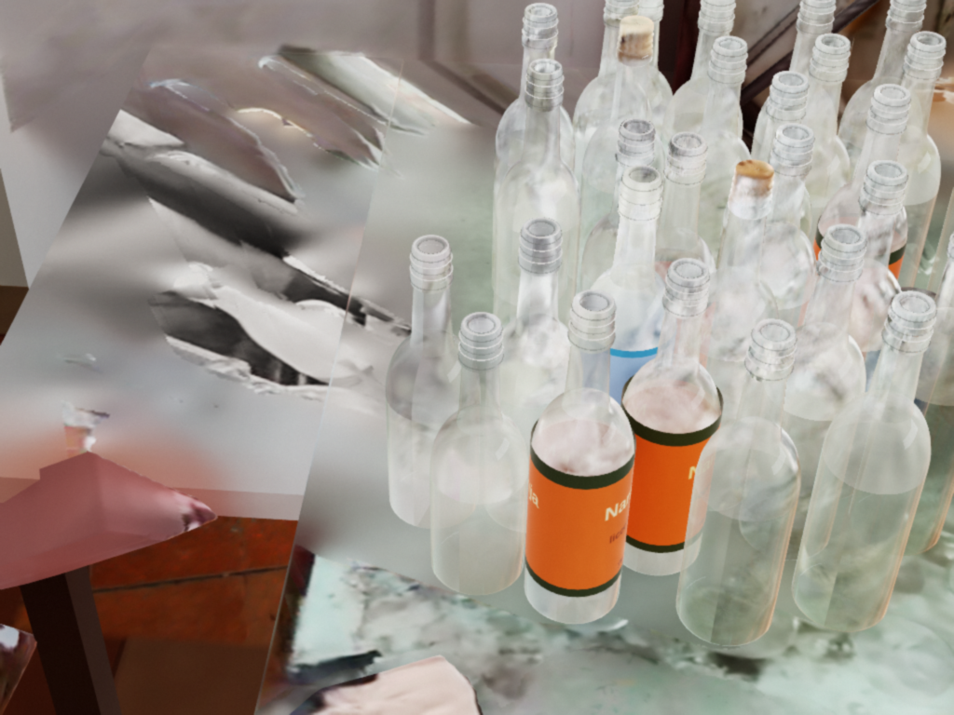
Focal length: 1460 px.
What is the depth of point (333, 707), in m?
1.001
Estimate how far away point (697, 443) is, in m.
1.012
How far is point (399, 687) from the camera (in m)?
1.015
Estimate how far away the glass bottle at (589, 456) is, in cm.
98.3
